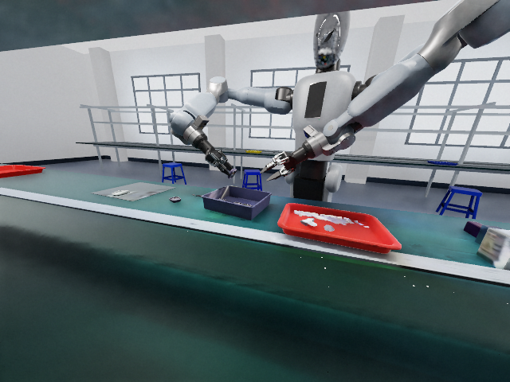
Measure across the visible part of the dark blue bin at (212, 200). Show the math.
Real span ≈ 26.0 cm
Opposite edges: (201, 196), (265, 207)
Span in pixels = √((265 − 201)² + (207 − 196)²) = 65 px
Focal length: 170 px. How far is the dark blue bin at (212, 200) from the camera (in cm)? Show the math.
Depth = focal length × real span ÷ span in pixels = 170 × 26.0 ÷ 65 = 68.0 cm
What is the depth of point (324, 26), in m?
0.665
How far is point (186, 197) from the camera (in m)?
0.808
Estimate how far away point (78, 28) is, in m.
0.385
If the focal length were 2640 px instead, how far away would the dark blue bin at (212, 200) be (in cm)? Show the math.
Depth = focal length × real span ÷ span in pixels = 2640 × 26.0 ÷ 65 = 1056.0 cm
